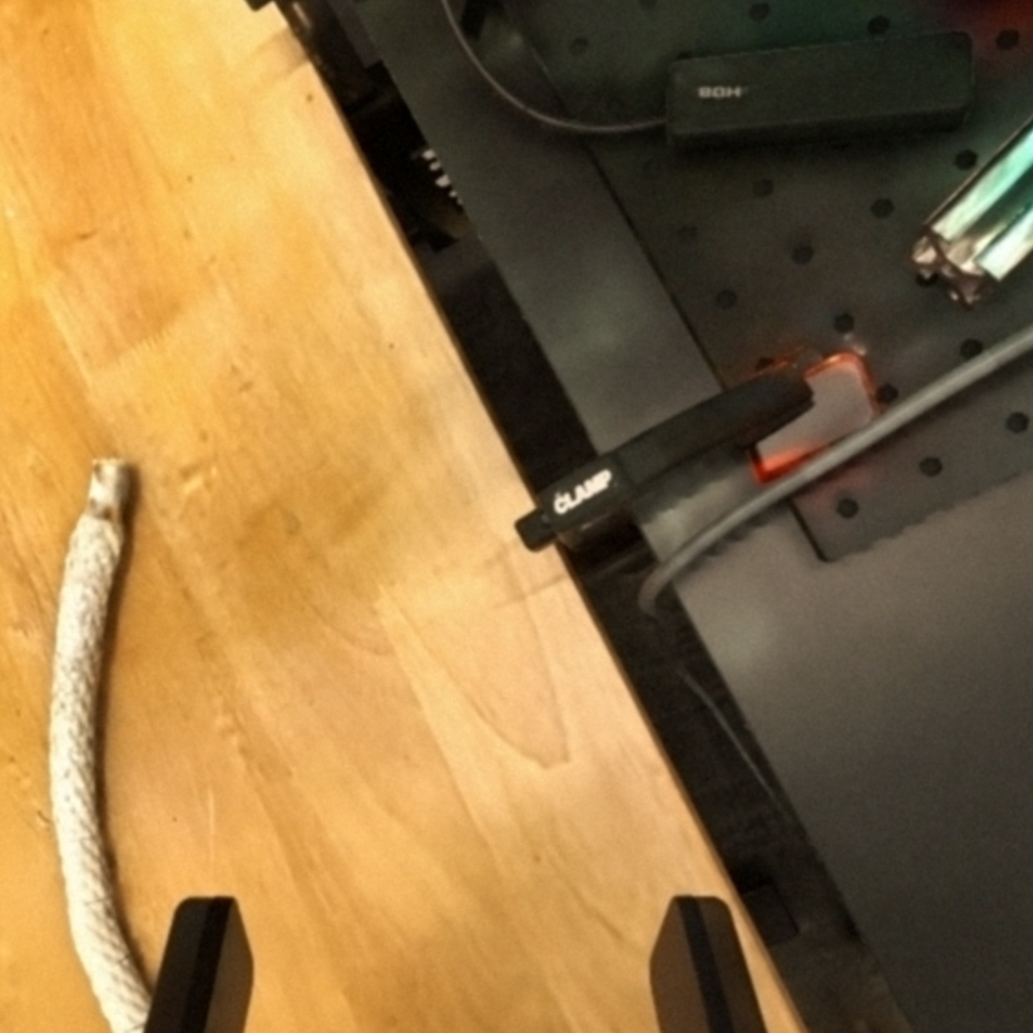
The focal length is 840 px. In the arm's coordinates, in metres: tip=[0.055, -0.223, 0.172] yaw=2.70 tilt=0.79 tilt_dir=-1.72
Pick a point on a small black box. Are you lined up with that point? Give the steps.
Small black box: at (907, 97)
Going straight down, the gripper lands at: (591, 736)
Offset right in the image ≈ 0.093 m
Offset up in the image ≈ 0.191 m
Image right, in the arm's axes = (cos(yaw), sin(yaw)) = (cos(2.70), sin(2.70)) = (-0.904, 0.427)
Image up, in the arm's axes = (-sin(yaw), cos(yaw)) = (-0.427, -0.904)
Move = offset right × image right + offset up × image up = 0.093 × (-0.904, 0.427) + 0.191 × (-0.427, -0.904) = (-0.166, -0.133) m
Goal = tip + move = (0.055, -0.223) + (-0.166, -0.133) = (-0.111, -0.356) m
Length of the move = √((-0.166)² + (-0.133)²) = 0.213 m
Lined up (within 0.02 m)? 0.213 ≥ 0.02, so no
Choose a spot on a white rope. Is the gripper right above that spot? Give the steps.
White rope: at (77, 811)
Going straight down, the gripper lands at: (591, 736)
Offset right in the image ≈ -0.202 m
Offset up in the image ≈ -0.036 m
Image right, in the arm's axes = (cos(yaw), sin(yaw)) = (cos(2.70), sin(2.70)) = (-0.904, 0.427)
Image up, in the arm's axes = (-sin(yaw), cos(yaw)) = (-0.427, -0.904)
Move = offset right × image right + offset up × image up = -0.202 × (-0.904, 0.427) + (-0.036) × (-0.427, -0.904) = (0.198, -0.054) m
Goal = tip + move = (0.055, -0.223) + (0.198, -0.054) = (0.253, -0.277) m
Length of the move = √(0.198² + (-0.054)²) = 0.205 m
Lined up (within 0.02 m)? 0.205 ≥ 0.02, so no
